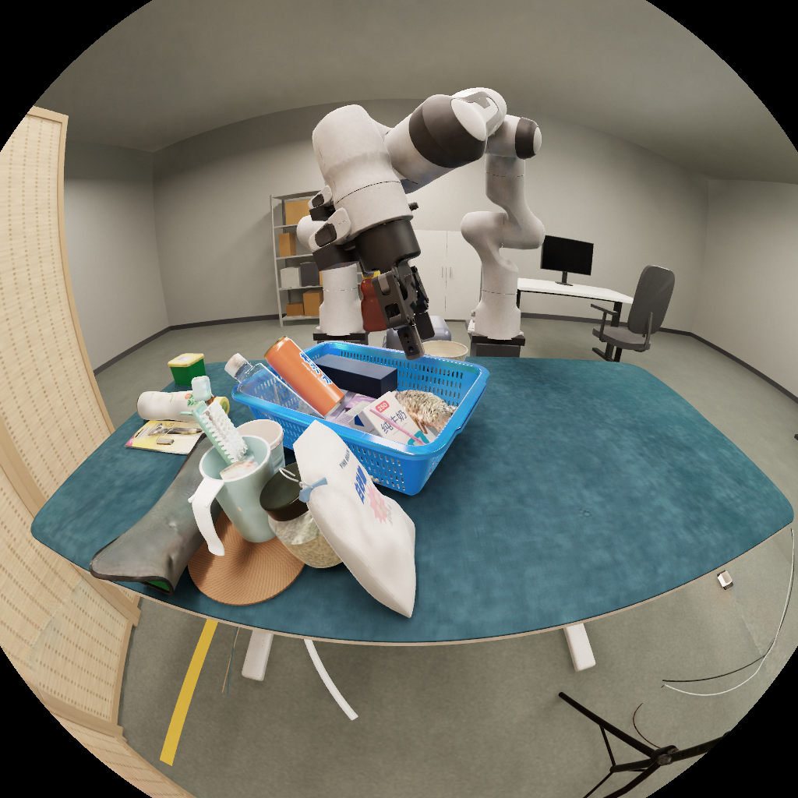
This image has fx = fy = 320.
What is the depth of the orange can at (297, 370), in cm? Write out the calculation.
Physical size ~ 14.6 cm
Edge pixels: (272, 344), (335, 409)
Size in pixels = sqrt((335 - 272)**2 + (409 - 344)**2) = 91 px
Distance from the camera = focal length * physical size / size in pixels = 320 * 14.6 / 91 = 51.3 cm
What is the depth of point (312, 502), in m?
0.21
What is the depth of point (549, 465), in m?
0.45
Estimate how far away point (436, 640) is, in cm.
23.8
